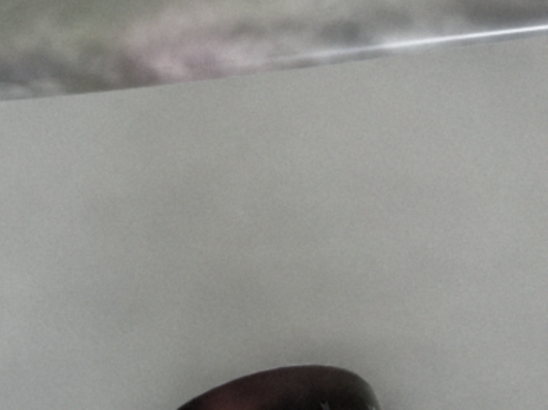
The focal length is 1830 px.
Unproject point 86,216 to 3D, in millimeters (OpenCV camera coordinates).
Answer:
(-33, 2, 327)

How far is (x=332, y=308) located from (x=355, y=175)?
27 millimetres

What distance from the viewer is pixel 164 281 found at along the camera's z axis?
31.8cm

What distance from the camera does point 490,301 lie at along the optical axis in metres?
0.311

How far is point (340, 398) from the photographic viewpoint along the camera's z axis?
0.855 feet

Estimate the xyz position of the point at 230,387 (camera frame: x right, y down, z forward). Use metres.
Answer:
(-0.006, 0.026, 0.258)

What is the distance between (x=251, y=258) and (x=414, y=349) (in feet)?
0.110

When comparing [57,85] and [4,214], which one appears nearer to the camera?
[57,85]

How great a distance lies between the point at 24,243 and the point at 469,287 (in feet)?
0.260

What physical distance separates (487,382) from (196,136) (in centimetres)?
7.2

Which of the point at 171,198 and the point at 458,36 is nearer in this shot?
the point at 458,36

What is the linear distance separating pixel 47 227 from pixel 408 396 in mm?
72

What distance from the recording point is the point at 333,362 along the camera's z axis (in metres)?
0.307

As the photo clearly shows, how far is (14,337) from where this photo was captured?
0.315m

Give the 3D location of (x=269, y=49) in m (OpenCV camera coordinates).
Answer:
(0.000, -0.017, 0.195)

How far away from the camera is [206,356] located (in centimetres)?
31.0

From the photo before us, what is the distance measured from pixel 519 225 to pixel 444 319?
0.023 metres

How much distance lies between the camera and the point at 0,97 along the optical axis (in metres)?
0.204

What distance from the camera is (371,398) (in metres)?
0.267

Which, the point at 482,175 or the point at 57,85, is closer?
the point at 57,85

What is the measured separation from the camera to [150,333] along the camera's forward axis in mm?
313
